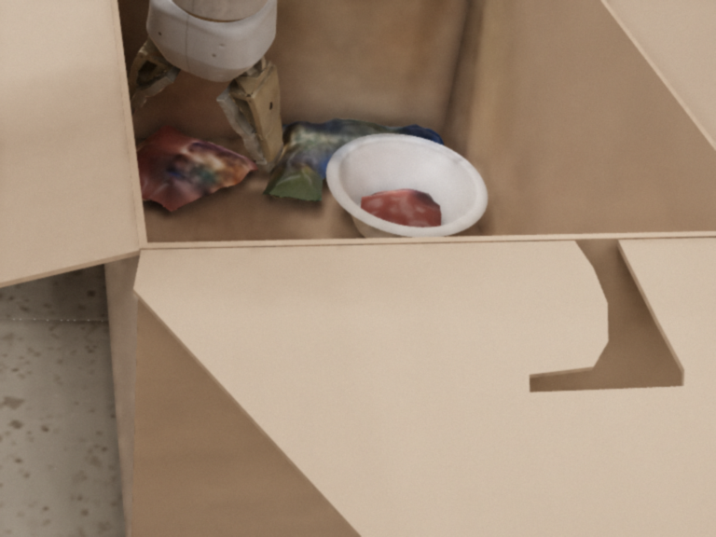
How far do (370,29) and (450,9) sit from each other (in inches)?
2.87

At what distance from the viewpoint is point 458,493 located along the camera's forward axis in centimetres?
39.3

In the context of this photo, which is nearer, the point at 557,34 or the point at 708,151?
the point at 708,151

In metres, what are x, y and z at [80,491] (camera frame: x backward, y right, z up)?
(-0.669, -0.177, -0.142)

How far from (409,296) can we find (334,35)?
20.18 inches

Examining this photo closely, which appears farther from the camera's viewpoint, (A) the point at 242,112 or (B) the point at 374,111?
(B) the point at 374,111

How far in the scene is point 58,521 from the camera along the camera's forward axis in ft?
2.13

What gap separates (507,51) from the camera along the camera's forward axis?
844 mm

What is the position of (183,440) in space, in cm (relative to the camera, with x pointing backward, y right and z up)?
(-53.5, -8.9, -8.8)

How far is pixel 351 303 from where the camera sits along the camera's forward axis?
0.44 metres

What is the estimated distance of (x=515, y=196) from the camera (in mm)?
846

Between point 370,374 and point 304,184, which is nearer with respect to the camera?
point 370,374

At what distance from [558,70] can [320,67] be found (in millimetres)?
256

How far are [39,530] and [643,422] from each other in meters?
0.39

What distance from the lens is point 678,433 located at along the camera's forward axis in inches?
16.95

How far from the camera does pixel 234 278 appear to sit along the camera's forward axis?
44.1 cm

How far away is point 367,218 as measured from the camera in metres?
0.83

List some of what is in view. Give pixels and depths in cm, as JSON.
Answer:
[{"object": "red bag", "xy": [189, 175], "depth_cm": 88.7}]
